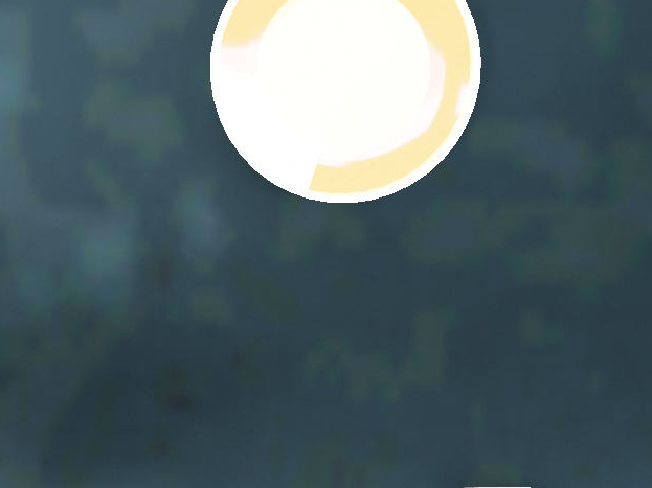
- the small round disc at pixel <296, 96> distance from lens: 0.168 m
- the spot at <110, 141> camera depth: 0.174 m
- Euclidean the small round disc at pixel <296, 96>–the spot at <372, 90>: 0.008 m
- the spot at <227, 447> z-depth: 0.182 m
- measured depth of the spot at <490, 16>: 0.175 m
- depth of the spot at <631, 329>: 0.184 m
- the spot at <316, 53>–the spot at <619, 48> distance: 0.035 m
